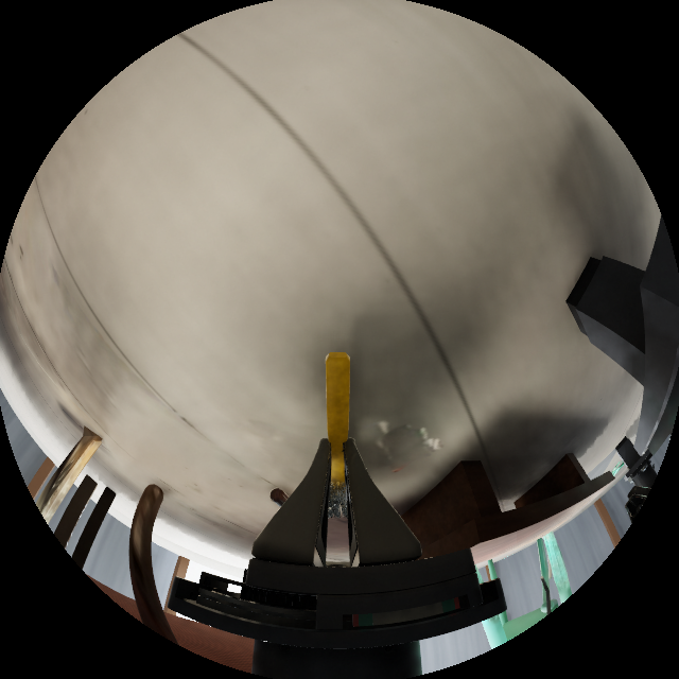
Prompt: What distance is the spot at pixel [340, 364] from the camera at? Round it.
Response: Estimated at 9 cm.

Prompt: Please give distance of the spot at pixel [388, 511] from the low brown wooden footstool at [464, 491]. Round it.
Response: It comes to 14 cm.

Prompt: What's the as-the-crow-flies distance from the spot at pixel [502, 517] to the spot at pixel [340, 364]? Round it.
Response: approx 15 cm

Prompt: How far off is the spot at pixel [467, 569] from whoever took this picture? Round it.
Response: About 4 cm.

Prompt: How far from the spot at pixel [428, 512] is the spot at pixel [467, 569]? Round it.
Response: Around 18 cm, point to point.

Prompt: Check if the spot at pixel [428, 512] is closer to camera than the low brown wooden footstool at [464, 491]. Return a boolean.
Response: False

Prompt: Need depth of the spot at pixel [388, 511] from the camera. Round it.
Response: Estimated at 7 cm.

